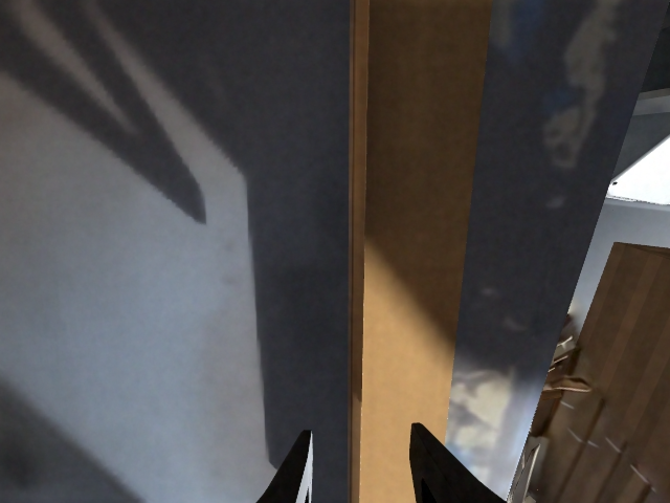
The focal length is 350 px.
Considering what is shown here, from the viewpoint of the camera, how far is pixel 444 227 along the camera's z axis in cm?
13.6

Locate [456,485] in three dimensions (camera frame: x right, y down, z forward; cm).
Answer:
(2.6, 5.0, 7.4)

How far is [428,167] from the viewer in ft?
0.425

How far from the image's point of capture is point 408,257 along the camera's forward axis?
0.140m

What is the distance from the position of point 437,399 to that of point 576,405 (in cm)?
164.3

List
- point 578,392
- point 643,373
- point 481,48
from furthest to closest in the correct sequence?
point 578,392, point 643,373, point 481,48

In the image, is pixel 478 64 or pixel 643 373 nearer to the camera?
pixel 478 64

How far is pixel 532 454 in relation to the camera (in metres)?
1.365

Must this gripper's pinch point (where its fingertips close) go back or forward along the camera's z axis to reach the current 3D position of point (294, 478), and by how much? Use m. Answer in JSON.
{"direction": "back", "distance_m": 0.030}

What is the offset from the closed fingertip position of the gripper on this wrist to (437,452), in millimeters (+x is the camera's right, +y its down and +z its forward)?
(18, -10, -23)

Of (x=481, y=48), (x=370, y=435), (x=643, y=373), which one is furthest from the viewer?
(x=643, y=373)

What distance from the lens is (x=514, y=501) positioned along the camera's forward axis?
1.432m

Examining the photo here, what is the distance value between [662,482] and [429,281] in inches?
59.96

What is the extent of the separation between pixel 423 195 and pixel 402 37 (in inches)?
2.15

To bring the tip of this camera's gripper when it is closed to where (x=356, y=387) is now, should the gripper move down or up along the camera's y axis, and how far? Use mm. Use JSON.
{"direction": "up", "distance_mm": 19}

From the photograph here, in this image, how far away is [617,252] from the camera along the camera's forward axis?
50.30 inches

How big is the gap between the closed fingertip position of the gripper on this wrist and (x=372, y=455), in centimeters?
7.2

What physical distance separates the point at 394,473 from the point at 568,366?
1.632 meters

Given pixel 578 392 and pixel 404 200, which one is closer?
pixel 404 200

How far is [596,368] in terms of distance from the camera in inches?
52.12

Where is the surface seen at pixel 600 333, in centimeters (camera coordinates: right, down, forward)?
(101.3, 31.4, 131.8)

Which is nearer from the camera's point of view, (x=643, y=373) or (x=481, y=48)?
(x=481, y=48)

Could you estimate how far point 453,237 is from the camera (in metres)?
0.137

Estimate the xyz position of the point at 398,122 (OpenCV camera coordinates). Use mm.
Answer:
(23, -47, 125)

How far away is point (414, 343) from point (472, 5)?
5.02 inches

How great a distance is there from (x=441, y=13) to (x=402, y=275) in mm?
94

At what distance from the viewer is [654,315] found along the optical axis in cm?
112.6
